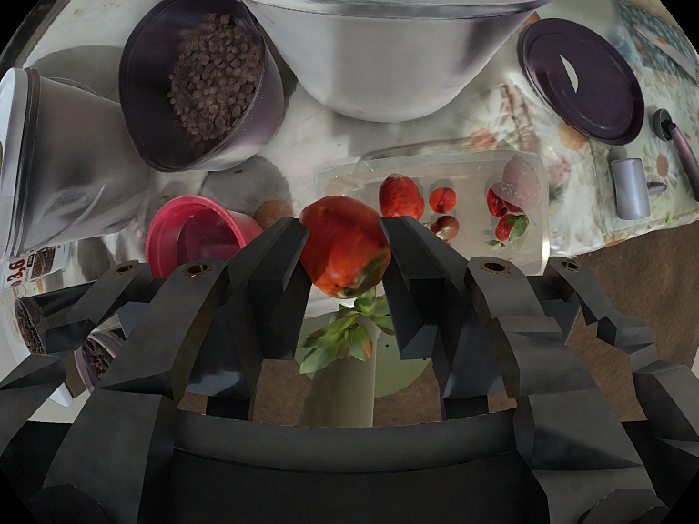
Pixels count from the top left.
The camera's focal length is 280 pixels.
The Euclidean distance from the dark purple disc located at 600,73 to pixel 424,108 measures 23.6 cm.
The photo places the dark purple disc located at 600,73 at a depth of 16.7 cm.
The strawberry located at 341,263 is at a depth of 9.1 cm.
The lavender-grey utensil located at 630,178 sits 16.3 cm from the camera.
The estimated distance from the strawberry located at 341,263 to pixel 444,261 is 3.9 cm.
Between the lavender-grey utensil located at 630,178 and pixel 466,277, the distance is 28.7 cm.
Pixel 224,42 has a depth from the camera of 20.7 cm.
